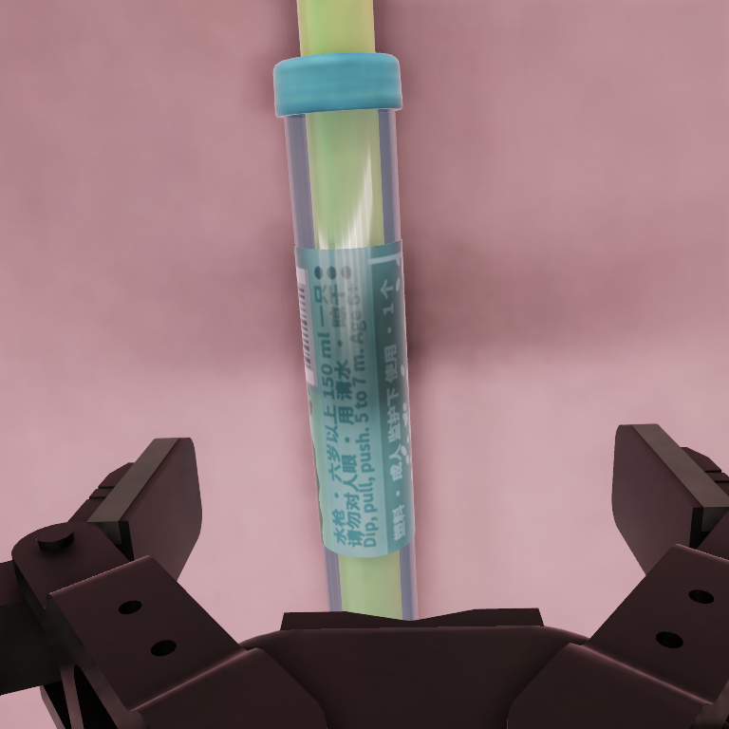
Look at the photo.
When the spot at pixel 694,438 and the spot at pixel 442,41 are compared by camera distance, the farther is the spot at pixel 694,438.
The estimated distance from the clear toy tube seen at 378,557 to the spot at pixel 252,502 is 50 millimeters.
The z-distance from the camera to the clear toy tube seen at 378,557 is 192 millimeters.
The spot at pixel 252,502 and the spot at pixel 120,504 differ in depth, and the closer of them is the spot at pixel 120,504.
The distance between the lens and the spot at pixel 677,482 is 114 millimeters.
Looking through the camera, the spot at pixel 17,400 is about 215 millimeters away.
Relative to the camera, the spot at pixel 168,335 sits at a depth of 208 millimeters.
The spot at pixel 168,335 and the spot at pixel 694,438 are 158 millimeters apart.
